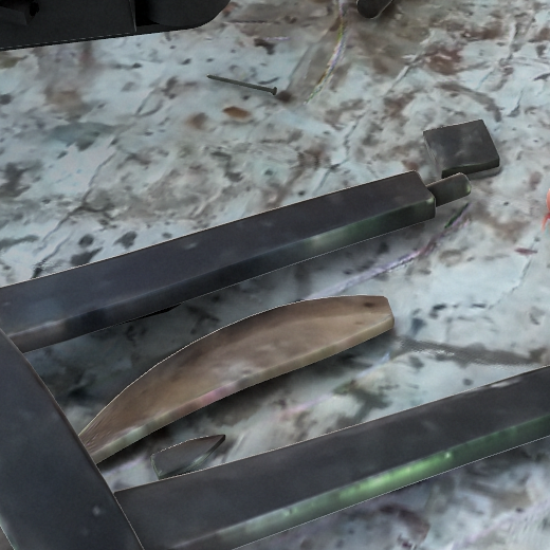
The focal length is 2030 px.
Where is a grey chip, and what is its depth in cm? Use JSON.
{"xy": [169, 460], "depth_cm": 100.5}
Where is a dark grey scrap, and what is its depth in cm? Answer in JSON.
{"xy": [465, 144], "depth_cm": 117.2}
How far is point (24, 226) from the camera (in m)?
1.144
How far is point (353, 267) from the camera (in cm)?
111.1
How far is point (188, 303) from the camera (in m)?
1.094
